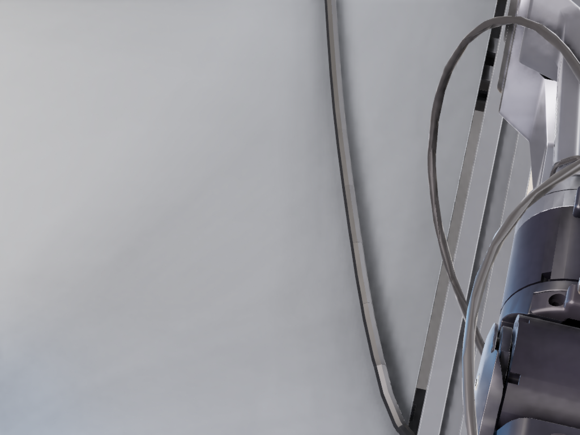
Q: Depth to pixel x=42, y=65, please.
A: around 124.8 cm
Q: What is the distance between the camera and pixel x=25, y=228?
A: around 119.1 cm
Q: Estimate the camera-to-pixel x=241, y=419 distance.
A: around 113.8 cm
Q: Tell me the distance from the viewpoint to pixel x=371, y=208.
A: around 120.9 cm
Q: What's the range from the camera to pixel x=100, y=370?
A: around 114.9 cm
